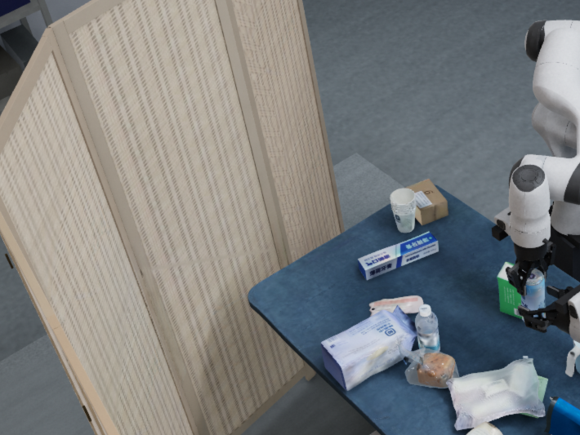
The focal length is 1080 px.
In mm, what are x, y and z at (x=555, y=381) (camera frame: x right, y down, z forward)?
(662, 409, 2698)

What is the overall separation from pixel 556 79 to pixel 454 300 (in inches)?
29.95

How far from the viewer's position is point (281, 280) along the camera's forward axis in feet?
10.272

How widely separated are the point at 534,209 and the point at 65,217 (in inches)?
41.92

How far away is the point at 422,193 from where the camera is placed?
3.219 m

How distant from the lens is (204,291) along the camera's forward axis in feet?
10.577

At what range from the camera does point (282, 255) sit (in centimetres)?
342.0

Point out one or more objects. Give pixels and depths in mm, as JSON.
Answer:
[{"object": "pale lavender wipes package", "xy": [356, 351], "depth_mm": 2744}, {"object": "brown bread", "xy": [435, 371], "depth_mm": 2702}, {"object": "clear water bottle", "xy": [426, 333], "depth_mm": 2755}, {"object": "translucent plastic bag", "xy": [500, 399], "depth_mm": 2614}]

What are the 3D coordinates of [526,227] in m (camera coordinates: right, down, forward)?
(0.517, 0.021, 2.369)

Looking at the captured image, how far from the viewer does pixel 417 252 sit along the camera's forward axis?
308.1 cm

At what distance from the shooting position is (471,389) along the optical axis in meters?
2.663

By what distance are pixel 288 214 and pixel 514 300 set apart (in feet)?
2.863

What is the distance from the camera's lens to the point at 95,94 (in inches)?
104.19

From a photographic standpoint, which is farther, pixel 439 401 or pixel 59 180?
pixel 439 401

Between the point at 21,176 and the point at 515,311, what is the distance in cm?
133.5

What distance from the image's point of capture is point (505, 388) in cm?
262.9

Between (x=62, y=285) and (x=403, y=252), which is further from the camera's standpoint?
(x=403, y=252)

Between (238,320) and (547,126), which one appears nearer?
(547,126)
